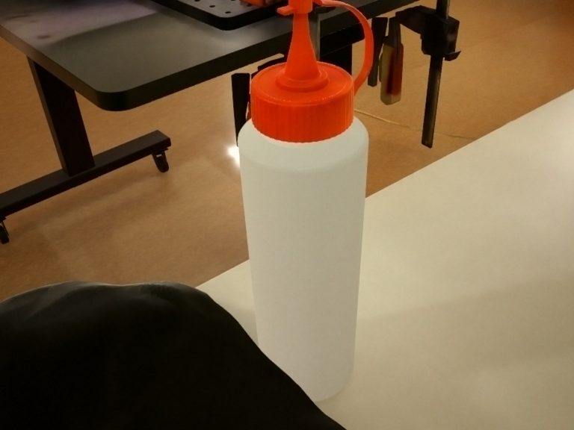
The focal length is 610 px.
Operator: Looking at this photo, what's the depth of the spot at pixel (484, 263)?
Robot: 16.1 in
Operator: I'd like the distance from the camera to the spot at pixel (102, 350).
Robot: 10.4 in
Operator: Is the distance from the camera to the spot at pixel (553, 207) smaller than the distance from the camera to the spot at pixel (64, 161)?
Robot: yes
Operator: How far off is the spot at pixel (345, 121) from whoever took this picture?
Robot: 9.2 in
